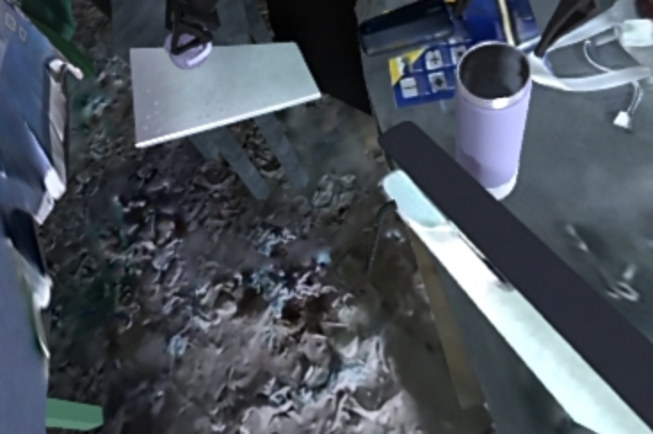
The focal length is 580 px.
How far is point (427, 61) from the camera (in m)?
0.77
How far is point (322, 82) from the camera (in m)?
1.40
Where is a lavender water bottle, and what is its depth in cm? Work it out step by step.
Pixel: (484, 72)
Edges: (455, 113), (524, 124)
Apparent span = √((524 − 455)² + (124 − 113)²) = 70 px
Physical span ≈ 6.5 cm
Distance = focal length × physical span ÷ apparent span = 580 × 6.5 ÷ 70 = 53.9 cm
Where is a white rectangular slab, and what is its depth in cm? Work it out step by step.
Pixel: (171, 114)
Edges: (133, 98), (316, 85)
Apparent span = √((316 − 133)² + (98 − 85)²) = 183 px
Physical span ≈ 33.1 cm
Distance = focal length × physical span ÷ apparent span = 580 × 33.1 ÷ 183 = 104.9 cm
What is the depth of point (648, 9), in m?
0.73
